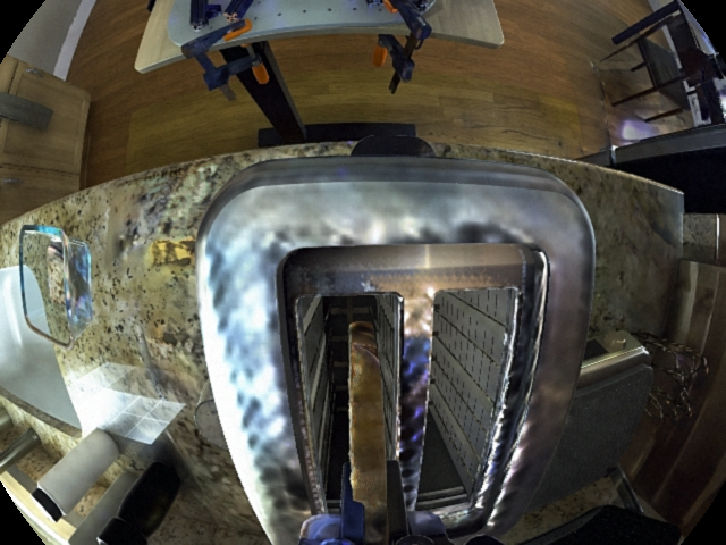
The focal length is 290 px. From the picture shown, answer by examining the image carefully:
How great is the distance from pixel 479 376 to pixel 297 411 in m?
0.116

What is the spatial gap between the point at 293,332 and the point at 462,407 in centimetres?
15.3

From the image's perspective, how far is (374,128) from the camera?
108.4cm

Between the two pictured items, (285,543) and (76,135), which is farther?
(76,135)

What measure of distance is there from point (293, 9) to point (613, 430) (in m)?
0.809

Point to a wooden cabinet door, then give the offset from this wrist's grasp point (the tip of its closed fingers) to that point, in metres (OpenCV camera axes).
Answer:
[68, 133], offset (-1.543, -0.810, 0.705)

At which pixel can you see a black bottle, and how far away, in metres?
(153, 485), 0.276 metres

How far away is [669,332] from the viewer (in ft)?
1.075

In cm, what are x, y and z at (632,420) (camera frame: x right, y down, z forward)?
(41.5, 22.8, 26.2)

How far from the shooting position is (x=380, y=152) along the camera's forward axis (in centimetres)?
14.7

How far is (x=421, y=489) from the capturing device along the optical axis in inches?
6.80

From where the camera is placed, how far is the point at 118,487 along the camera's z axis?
0.939 feet

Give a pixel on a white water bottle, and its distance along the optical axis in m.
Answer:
[95,457], 0.263 m

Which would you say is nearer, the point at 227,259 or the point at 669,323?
the point at 227,259

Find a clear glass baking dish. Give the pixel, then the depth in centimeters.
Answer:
(36, 292), 24.2 centimeters

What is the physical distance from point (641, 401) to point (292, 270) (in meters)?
0.513

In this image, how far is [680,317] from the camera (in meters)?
0.308

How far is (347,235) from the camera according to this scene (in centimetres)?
9.7

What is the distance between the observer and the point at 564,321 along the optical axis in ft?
0.351

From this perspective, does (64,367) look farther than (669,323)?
No

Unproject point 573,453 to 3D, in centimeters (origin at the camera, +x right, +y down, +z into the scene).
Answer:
(28.1, 24.1, 25.8)
